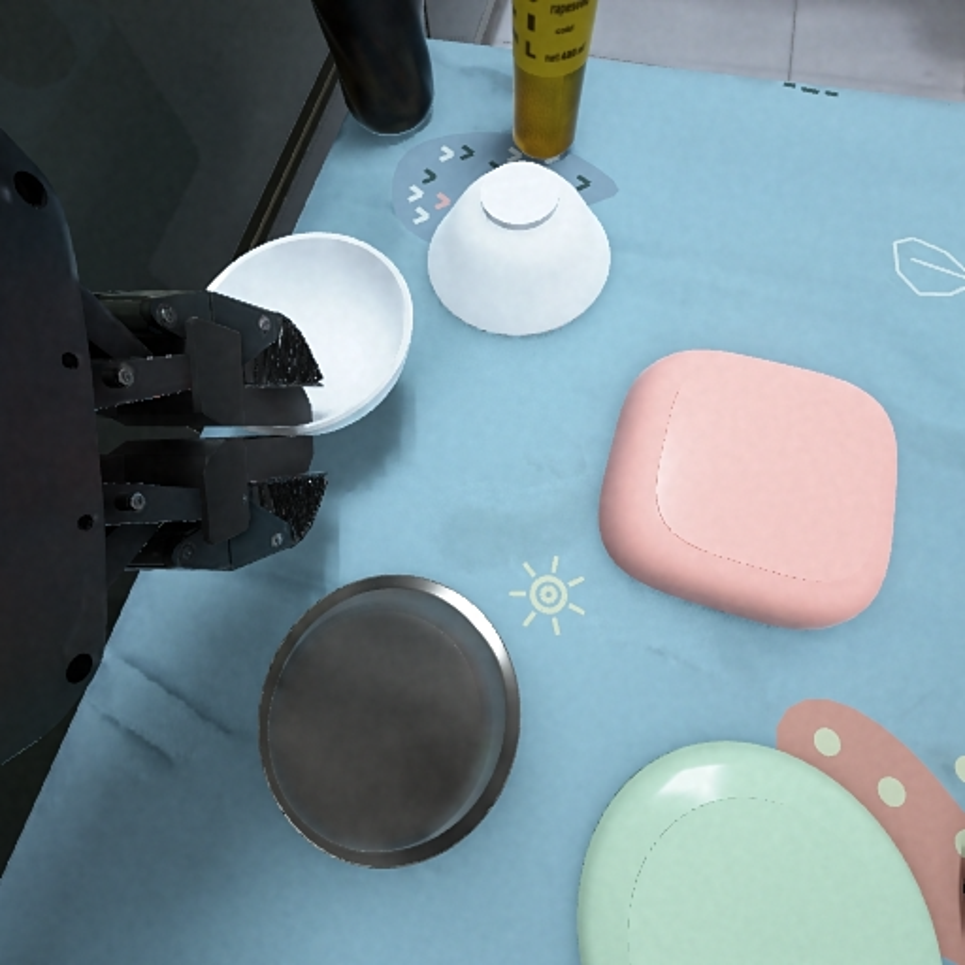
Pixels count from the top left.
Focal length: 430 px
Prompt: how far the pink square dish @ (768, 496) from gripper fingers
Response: approx. 207 mm

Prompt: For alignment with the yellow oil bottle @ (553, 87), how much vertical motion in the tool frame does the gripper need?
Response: up 189 mm

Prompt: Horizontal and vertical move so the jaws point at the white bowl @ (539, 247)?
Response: right 106 mm, up 92 mm

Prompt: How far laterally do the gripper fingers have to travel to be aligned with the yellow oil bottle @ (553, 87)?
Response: right 114 mm

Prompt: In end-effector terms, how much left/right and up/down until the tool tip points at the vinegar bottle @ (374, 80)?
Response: right 8 mm, up 209 mm

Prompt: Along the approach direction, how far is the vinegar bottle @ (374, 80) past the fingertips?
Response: approx. 103 mm

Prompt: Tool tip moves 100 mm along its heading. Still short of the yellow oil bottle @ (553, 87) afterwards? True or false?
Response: false

